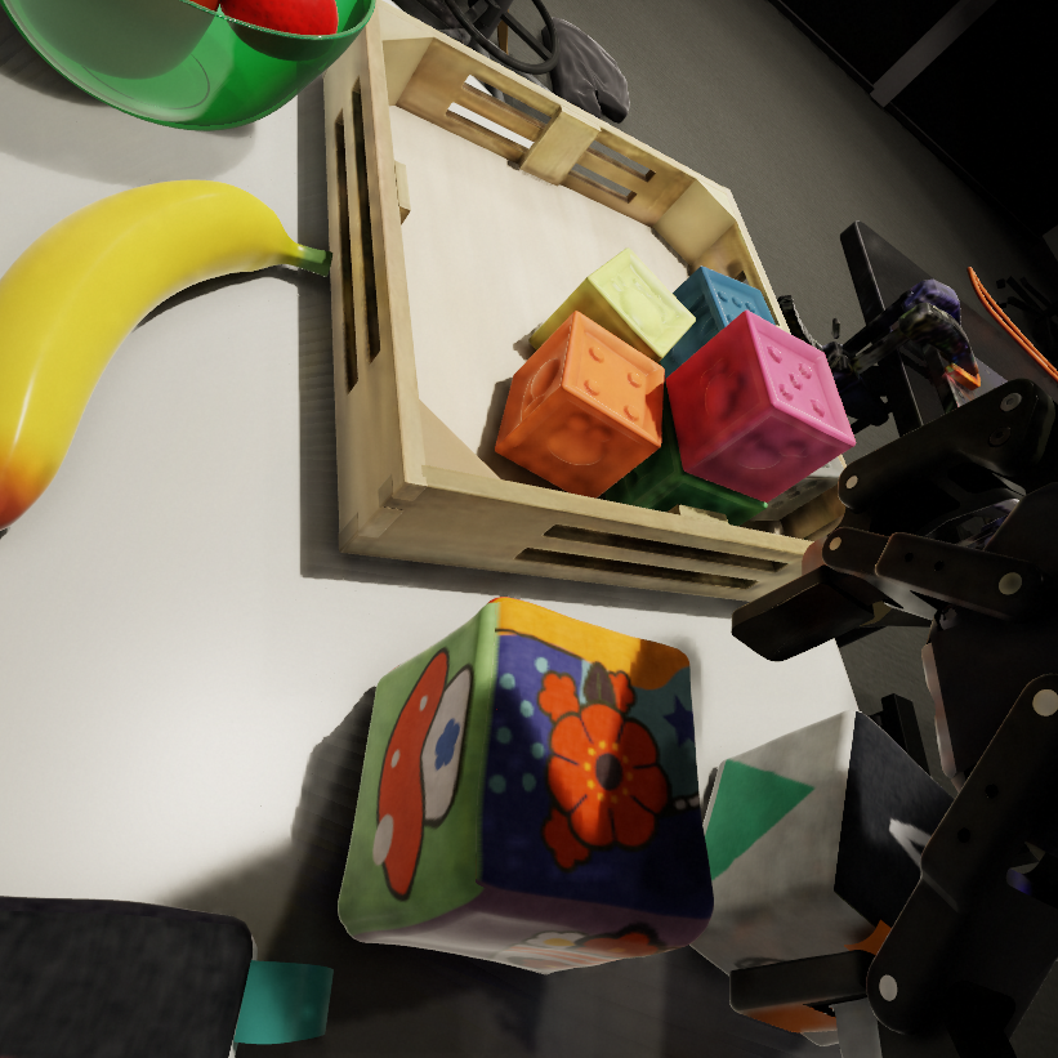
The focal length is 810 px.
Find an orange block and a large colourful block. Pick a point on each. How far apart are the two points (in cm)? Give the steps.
Orange block: pixel (574, 387), depth ≈ 33.4 cm
Large colourful block: pixel (499, 813), depth ≈ 19.2 cm
Gap in the image plane ≈ 11.2 cm
Depth gap = 33.4 - 19.2 = 14.2 cm
Total distance = √(gap in the image plane² + depth gap²) = √(11.2² + 14.2²) = 18.1 cm
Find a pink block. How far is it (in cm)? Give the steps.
Location: (753, 434)
Edge pixels: (708, 341), (799, 481)
Apparent size = √((799 - 708)² + (481 - 341)²) = 167 px
True size ≈ 7.4 cm
Depth = focal length · true size / apparent size = 810 · 7.4 / 167 = 35.9 cm
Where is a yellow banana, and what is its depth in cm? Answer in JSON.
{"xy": [126, 264], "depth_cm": 26.0}
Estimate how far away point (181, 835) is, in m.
0.218
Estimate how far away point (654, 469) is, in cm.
37.1
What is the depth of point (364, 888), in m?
0.212
